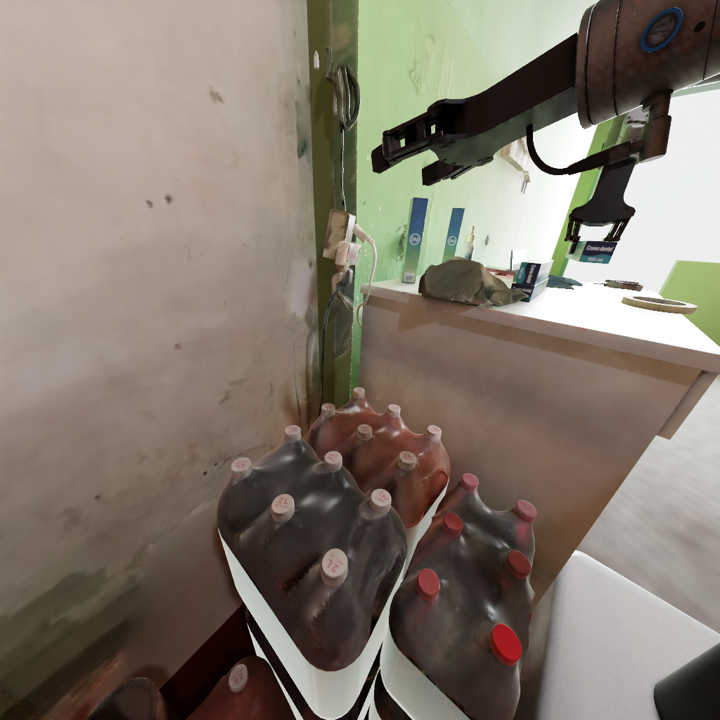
<question>How far back from the lens is the hanging power socket located at (342,249) (cm)?</question>
<answer>It's roughly 47.7 cm from the lens.</answer>
<question>Which has the lower depth value, the blue green toothpaste box located at (590,249) or the dark soda bottle pack located at (321,538)?</question>
<answer>The nearer one is the dark soda bottle pack.</answer>
<question>depth from camera for the crumpled grey-brown cloth located at (466,279)
Answer in cm.</question>
<answer>Depth: 45.8 cm.</answer>
